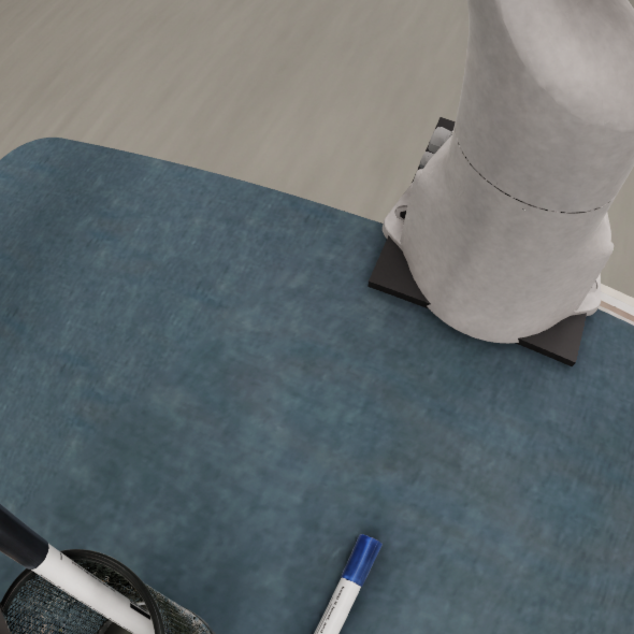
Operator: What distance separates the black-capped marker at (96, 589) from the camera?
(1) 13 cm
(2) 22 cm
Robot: 2
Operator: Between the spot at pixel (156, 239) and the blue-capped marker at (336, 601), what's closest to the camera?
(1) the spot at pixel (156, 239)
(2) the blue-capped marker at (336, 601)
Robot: 2
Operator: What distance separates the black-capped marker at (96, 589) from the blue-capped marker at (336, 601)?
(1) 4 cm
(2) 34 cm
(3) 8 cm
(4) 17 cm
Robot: 4
